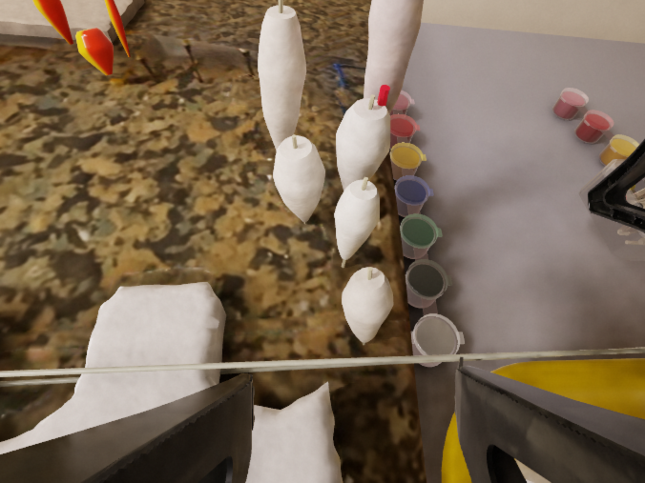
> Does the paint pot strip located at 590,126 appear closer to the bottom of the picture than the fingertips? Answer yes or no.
no
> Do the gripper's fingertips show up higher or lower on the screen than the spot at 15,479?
higher
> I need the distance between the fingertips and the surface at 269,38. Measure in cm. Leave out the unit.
10.9
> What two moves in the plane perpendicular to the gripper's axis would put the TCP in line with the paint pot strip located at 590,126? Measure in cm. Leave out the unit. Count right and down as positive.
[+20.4, -9.0]
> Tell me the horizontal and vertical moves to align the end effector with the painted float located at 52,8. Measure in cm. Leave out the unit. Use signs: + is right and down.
[-16.4, -14.3]
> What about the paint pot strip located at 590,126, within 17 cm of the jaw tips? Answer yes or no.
no
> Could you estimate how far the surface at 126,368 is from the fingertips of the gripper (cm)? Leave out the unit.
7.4
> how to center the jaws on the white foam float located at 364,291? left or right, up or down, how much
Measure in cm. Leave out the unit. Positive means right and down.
[+0.4, -1.4]
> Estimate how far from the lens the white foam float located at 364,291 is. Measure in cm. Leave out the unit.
11.7
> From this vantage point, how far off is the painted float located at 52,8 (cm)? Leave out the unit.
20.5
